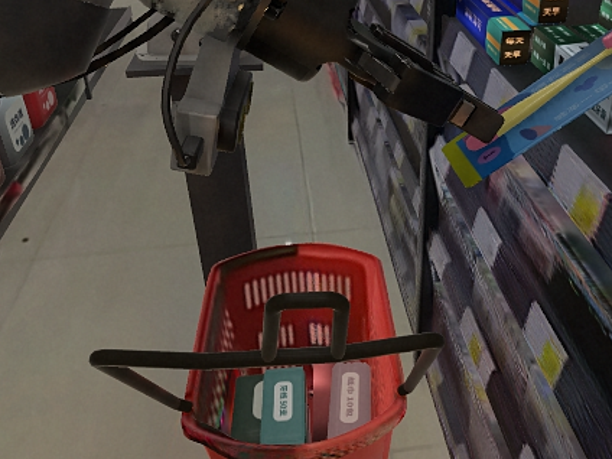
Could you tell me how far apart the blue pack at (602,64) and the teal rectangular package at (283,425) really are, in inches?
32.2 inches
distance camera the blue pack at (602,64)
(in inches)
16.5 inches
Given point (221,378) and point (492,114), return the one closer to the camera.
Point (492,114)
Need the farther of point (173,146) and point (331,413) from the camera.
Point (331,413)
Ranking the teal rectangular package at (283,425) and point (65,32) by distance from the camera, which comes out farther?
The teal rectangular package at (283,425)
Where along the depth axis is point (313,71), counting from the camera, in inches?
15.4 inches
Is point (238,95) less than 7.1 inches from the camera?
No
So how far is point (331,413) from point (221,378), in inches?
7.9 inches
